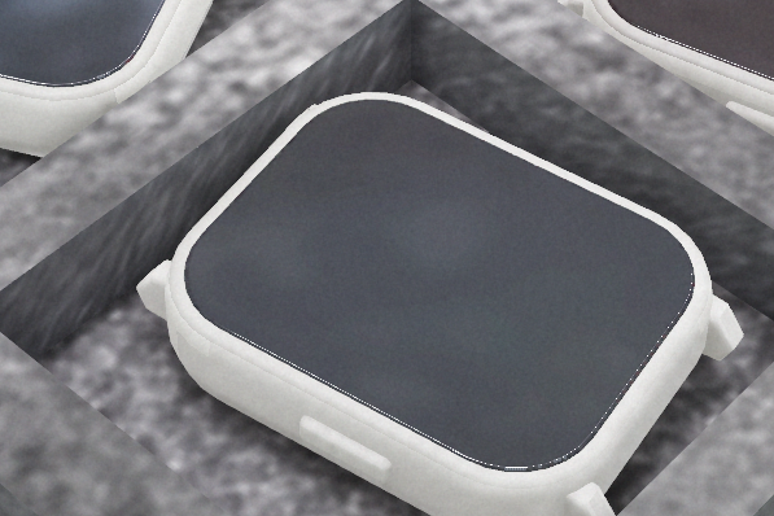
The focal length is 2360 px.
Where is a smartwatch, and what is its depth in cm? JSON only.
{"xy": [319, 289], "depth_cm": 22.5}
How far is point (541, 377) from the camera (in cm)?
21.9
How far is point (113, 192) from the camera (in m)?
0.232
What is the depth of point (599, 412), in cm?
21.7
